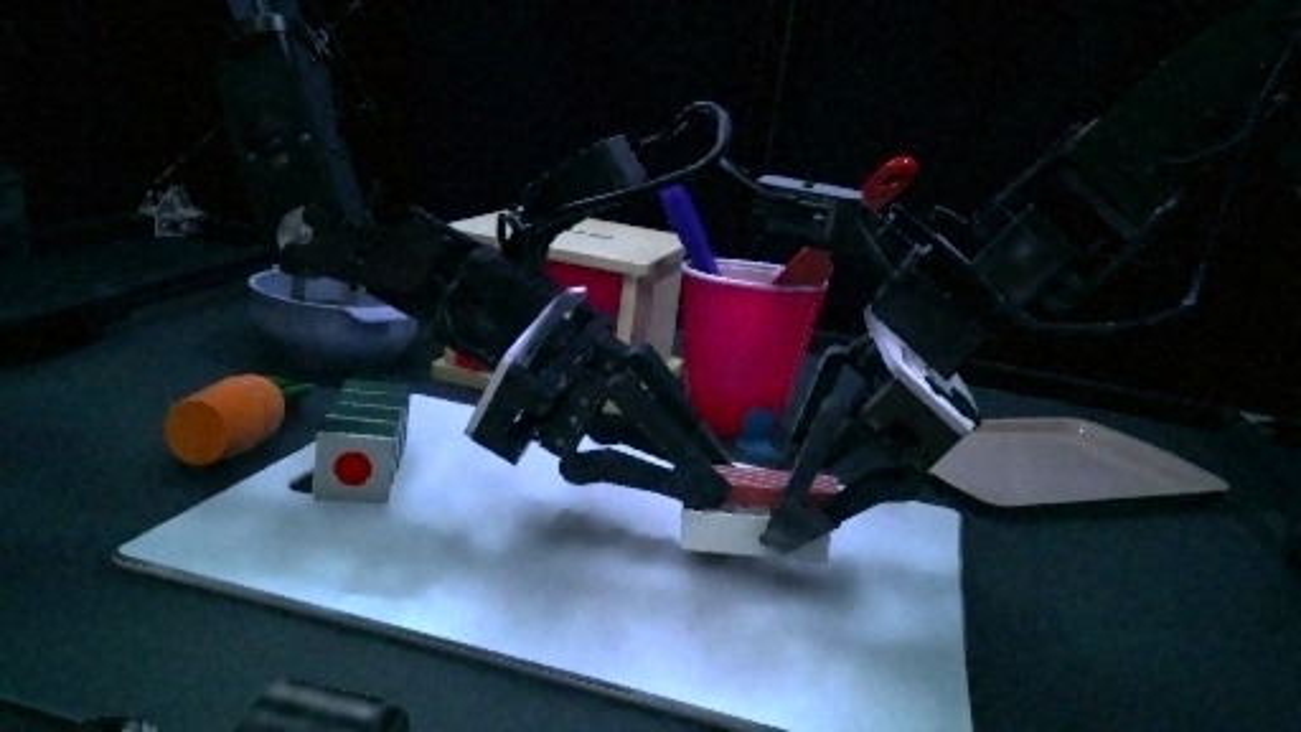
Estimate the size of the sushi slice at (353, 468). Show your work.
Real size ~ 4.1 cm
Opposite edges: (351, 502), (357, 419)
Apparent size = sqrt((357 - 351)**2 + (502 - 419)**2) = 83 px
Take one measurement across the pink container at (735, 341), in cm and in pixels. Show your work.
Real size ~ 7.8 cm
Opposite edges: (683, 337), (797, 369)
Apparent size = sqrt((797 - 683)**2 + (369 - 337)**2) = 118 px
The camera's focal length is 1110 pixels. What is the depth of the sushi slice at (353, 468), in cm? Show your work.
Depth = focal length * real size / apparent size = 1110 * 4.1 / 83 = 54.8 cm
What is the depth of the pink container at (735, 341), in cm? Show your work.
Depth = focal length * real size / apparent size = 1110 * 7.8 / 118 = 73.4 cm
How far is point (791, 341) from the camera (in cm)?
72.1
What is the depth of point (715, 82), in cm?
99.4
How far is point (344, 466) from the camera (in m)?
0.546
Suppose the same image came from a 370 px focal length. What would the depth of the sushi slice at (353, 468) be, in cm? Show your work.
Depth = focal length * real size / apparent size = 370 * 4.1 / 83 = 18.3 cm
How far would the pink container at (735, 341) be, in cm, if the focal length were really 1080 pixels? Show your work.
Depth = focal length * real size / apparent size = 1080 * 7.8 / 118 = 71.4 cm
